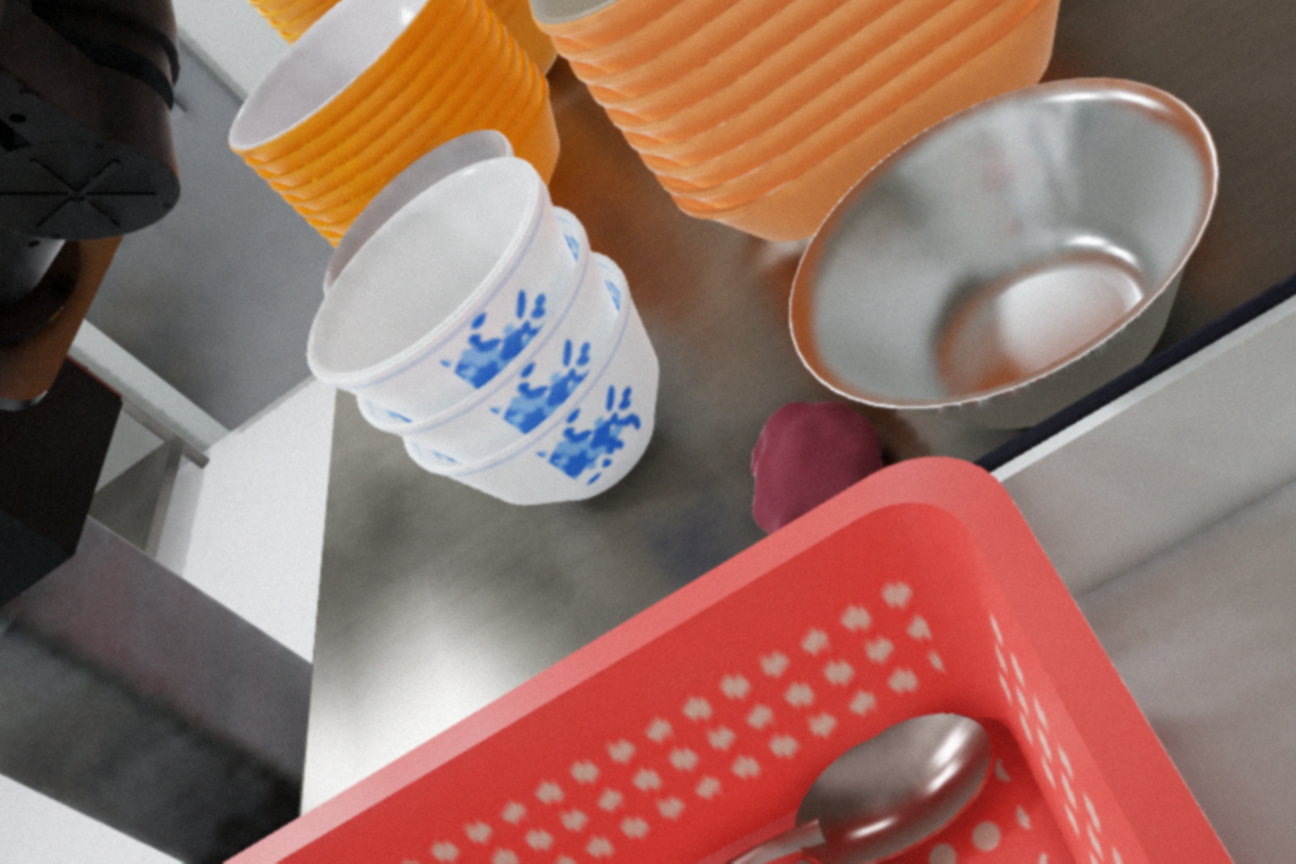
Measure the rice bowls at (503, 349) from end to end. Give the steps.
Actual size ≈ 14.3 cm
Edge pixels: (381, 227), (626, 472)
Size in the image = √((626 − 381)² + (472 − 227)²) = 346 px
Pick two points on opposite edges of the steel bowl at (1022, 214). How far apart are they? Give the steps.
Actual size ≈ 13.4 cm
Edge pixels: (814, 375), (1213, 140)
Size in the image = √((1213 − 814)² + (375 − 140)²) = 463 px
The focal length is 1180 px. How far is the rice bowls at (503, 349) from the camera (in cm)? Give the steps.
Distance from the camera = focal length × actual size ÷ size in the image = 1180 × 14.3 ÷ 346 = 48.8 cm
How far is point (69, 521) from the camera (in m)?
0.75
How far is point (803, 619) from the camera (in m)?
0.31
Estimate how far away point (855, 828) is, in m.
0.31
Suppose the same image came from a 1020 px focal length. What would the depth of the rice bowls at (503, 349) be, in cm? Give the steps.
Distance from the camera = focal length × actual size ÷ size in the image = 1020 × 14.3 ÷ 346 = 42.2 cm
